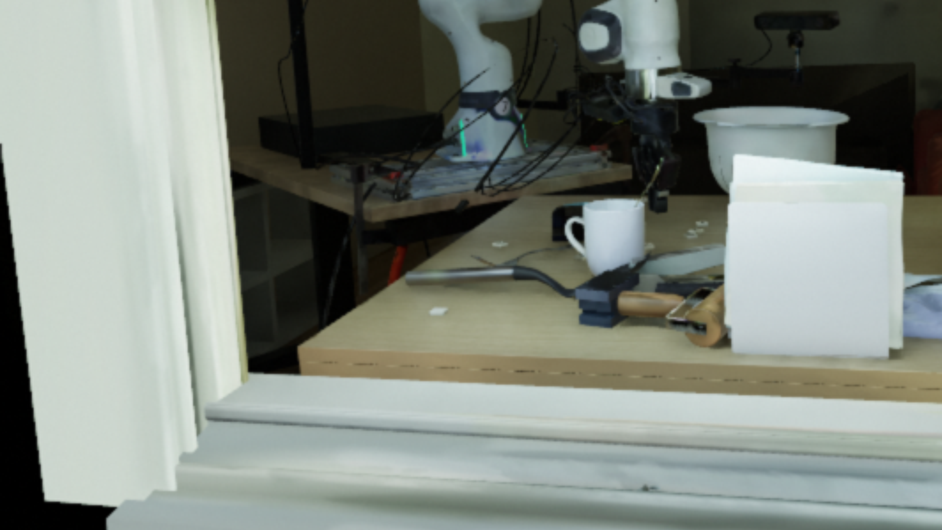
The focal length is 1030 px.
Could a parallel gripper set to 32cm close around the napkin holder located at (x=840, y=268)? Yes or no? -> yes
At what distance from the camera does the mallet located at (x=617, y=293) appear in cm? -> That's 118.6cm.
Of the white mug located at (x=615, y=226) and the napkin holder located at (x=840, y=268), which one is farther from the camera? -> The more distant is the white mug.
